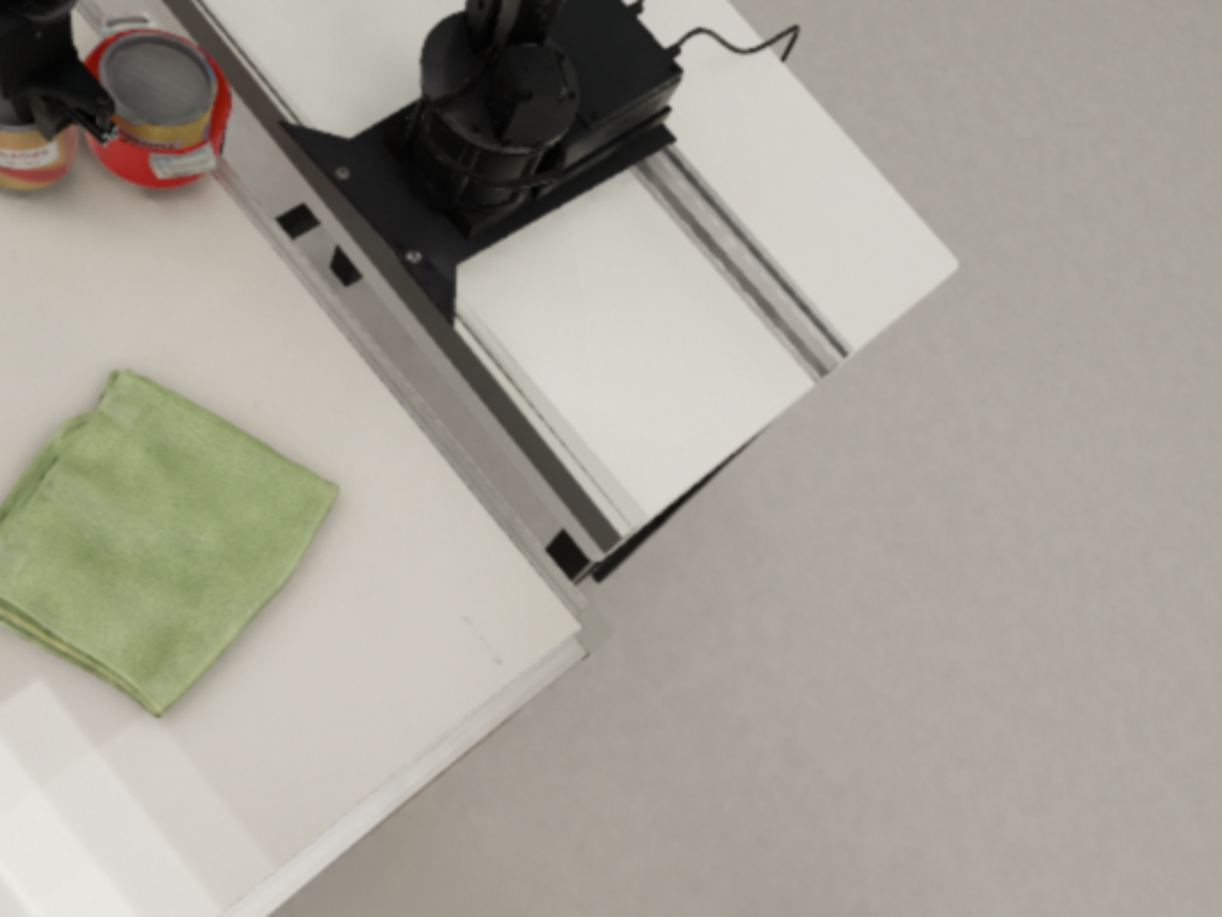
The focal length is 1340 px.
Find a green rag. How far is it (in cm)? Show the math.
Location: (134, 578)
Opposite edges: (74, 664), (217, 414)
Size in the image = sqrt((217 - 74)^2 + (664 - 414)^2) = 288 px
Actual size ≈ 16.3 cm
Depth = focal length * actual size / size in the image = 1340 * 16.3 / 288 = 75.8 cm
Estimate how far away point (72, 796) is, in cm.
69.6
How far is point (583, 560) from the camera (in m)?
1.08
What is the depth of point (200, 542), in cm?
74.6
